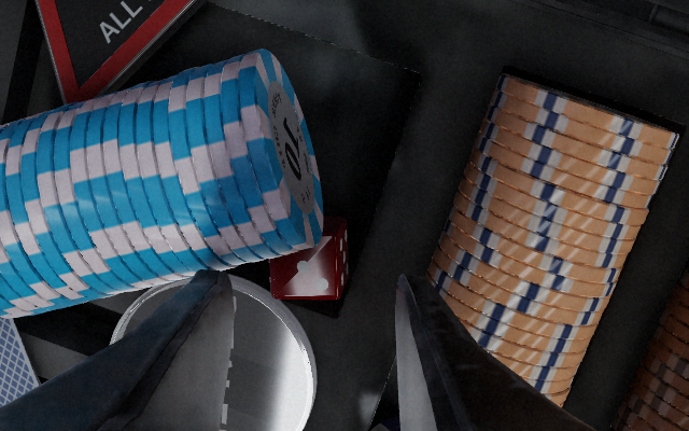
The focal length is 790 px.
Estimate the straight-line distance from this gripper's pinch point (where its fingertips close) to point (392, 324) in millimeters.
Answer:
43

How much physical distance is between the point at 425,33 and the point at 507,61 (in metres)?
0.018

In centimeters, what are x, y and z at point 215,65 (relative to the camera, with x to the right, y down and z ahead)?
(-2.4, -2.8, 14.7)

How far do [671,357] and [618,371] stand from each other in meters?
0.013

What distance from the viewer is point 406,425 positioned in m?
0.127

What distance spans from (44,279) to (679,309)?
0.129 m

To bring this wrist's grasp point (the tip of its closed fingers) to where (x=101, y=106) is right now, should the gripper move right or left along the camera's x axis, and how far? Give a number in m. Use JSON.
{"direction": "left", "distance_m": 0.040}

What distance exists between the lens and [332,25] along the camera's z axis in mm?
166

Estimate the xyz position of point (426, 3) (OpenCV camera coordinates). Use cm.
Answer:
(1.7, -4.4, 16.3)

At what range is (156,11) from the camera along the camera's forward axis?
16.4cm

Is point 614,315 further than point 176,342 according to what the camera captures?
Yes

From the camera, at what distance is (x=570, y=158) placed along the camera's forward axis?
15.2 centimetres

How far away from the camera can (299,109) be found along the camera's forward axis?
169mm

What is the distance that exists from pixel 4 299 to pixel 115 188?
0.115ft

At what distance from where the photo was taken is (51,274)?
14.7 cm

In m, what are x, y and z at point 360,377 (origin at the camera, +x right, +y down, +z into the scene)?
(0.004, 0.038, 0.183)

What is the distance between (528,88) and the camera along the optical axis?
0.155m

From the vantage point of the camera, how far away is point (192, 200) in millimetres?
138

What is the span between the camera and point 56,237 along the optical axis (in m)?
0.143

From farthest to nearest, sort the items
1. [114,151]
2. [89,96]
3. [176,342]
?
1. [89,96]
2. [114,151]
3. [176,342]

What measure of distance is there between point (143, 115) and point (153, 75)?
0.047m

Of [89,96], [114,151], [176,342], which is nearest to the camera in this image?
[176,342]

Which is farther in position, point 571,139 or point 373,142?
point 373,142

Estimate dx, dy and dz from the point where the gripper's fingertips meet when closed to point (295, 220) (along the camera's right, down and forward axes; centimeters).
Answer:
(-0.3, -0.8, -0.1)

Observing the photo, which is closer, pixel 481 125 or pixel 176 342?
pixel 176 342

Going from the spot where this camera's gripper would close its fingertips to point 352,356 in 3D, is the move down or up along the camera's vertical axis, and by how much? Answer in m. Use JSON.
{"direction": "down", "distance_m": 0.024}

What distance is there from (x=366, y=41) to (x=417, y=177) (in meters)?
0.031
